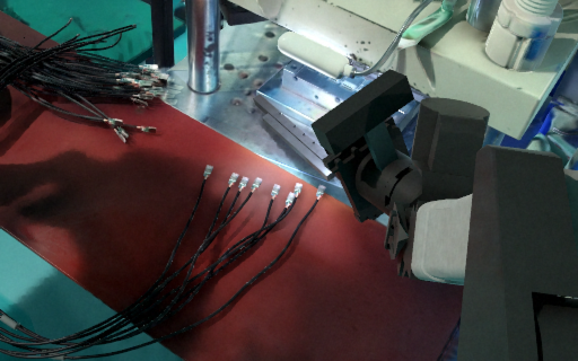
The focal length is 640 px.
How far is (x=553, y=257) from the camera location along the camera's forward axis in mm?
237

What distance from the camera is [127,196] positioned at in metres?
0.743

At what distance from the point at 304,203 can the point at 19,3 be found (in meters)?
0.630

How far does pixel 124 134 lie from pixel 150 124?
4.0 centimetres

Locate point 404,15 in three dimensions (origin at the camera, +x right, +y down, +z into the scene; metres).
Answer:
(0.112, -0.160, 0.618)

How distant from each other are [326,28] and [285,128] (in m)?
0.193

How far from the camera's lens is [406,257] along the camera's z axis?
47.6 cm

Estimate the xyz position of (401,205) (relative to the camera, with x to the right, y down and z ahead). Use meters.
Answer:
(0.091, 0.021, 0.515)

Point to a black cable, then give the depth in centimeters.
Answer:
(274,192), 76.2 centimeters

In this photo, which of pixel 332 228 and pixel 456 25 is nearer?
pixel 456 25

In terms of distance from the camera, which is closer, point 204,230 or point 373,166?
point 373,166

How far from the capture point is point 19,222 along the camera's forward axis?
2.319 feet

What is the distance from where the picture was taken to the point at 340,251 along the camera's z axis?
2.358 feet

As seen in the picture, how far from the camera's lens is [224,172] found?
0.780m

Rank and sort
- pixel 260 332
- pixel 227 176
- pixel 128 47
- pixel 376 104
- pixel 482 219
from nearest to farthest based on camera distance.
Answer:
pixel 482 219
pixel 376 104
pixel 260 332
pixel 227 176
pixel 128 47

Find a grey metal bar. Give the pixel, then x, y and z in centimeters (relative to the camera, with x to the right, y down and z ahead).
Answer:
(303, 149), at (1.7, -3.8, 77.7)

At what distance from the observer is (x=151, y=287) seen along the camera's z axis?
2.148 ft

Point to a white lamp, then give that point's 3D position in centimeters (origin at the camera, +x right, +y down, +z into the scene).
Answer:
(292, 44), at (0.4, -13.9, 65.3)

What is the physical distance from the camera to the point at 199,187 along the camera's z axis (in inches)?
29.96

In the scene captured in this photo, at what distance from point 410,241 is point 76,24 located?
0.769 metres
